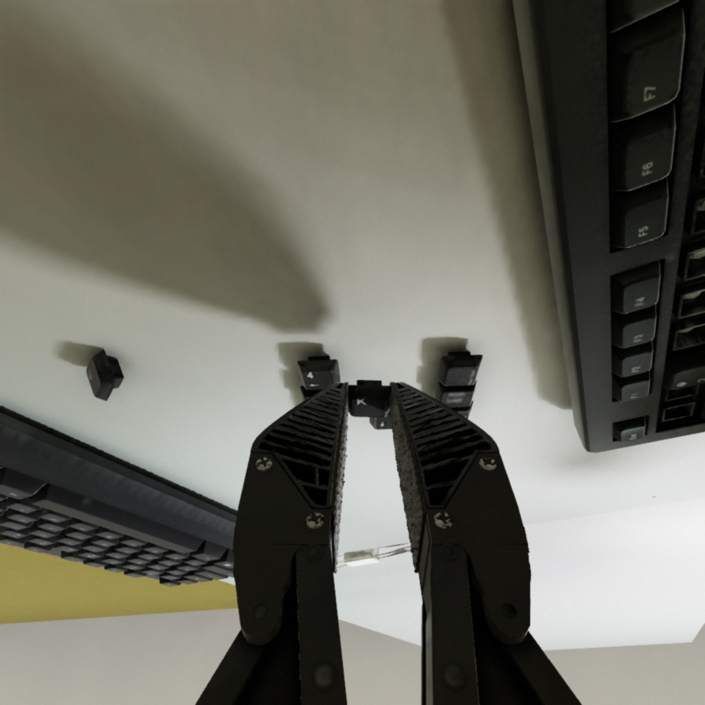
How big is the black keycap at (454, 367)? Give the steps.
True size ≈ 1.7 cm
Endpoints: (440, 365), (478, 372)
Size in pixels = √((478 − 440)² + (372 − 365)²) = 39 px
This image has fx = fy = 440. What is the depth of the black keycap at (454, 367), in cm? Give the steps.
Depth = focal length × true size ÷ size in pixels = 440 × 1.7 ÷ 39 = 19.2 cm
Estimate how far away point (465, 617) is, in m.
0.089
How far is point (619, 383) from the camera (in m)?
0.171
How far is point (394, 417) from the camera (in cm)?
16.0
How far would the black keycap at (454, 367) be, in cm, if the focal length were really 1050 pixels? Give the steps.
Depth = focal length × true size ÷ size in pixels = 1050 × 1.7 ÷ 39 = 45.8 cm
